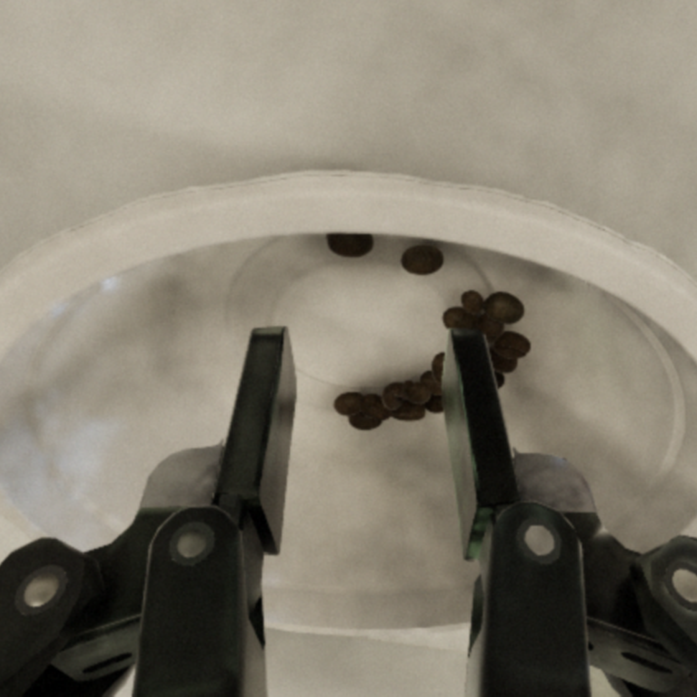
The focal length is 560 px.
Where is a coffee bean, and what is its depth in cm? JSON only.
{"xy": [424, 254], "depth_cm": 13.1}
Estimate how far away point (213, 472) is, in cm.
8.9
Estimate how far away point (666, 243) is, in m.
0.136
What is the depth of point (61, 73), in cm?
11.0
